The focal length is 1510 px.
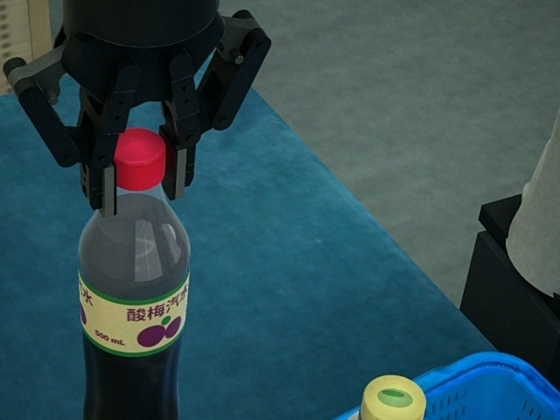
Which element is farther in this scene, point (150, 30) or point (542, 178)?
point (542, 178)

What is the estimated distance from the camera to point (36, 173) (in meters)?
1.423

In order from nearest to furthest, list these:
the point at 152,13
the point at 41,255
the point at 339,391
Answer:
the point at 152,13, the point at 339,391, the point at 41,255

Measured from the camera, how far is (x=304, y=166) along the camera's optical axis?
146.3cm

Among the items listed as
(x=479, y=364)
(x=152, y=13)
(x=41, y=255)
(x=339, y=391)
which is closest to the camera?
(x=152, y=13)

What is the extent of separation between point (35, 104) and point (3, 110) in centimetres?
78.8

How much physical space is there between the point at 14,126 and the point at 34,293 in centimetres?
22.8

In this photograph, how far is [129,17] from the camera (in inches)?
26.75

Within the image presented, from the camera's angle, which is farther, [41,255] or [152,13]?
[41,255]

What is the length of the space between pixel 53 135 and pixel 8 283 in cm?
60.4

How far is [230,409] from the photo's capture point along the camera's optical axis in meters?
1.232

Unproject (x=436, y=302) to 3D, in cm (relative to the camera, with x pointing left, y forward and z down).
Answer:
(-13.9, 134.3, 8.2)

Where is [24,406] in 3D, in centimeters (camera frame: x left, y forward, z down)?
(20.6, 121.7, 15.9)

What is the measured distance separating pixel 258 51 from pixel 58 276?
0.617 m

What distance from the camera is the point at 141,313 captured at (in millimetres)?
826

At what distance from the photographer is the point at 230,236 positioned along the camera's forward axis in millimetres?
1382

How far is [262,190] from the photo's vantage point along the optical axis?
143.3 cm

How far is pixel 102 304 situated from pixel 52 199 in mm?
588

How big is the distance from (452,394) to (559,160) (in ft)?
0.840

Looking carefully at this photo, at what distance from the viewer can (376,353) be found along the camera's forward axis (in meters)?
1.291

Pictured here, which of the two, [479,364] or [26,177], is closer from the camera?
[479,364]

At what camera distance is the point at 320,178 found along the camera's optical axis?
4.766ft

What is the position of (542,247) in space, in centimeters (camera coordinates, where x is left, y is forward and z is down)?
(-23.2, 133.4, 3.3)
